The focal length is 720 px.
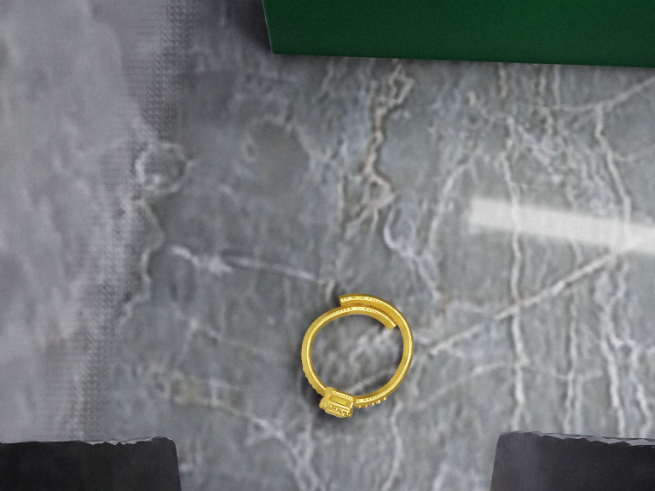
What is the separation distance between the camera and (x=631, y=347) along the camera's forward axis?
0.141 metres

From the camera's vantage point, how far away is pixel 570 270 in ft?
0.470

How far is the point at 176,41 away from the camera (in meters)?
0.152

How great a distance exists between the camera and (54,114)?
0.150m

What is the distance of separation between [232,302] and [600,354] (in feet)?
0.239

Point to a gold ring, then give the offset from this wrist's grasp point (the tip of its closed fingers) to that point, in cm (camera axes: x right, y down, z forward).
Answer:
(335,401), offset (0.2, 0.7, 4.6)

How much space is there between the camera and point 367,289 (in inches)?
5.63

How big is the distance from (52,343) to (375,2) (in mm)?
89

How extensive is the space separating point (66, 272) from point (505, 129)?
0.094m

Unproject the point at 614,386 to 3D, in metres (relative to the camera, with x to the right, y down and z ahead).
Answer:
(0.056, 0.027, 0.139)

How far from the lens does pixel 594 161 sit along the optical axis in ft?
0.483

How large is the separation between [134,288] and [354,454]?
0.177 feet

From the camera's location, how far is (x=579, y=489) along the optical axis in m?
0.060

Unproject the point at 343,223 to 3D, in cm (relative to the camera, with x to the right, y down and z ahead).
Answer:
(0.3, -0.4, 14.5)

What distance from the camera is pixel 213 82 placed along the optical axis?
15.1 centimetres
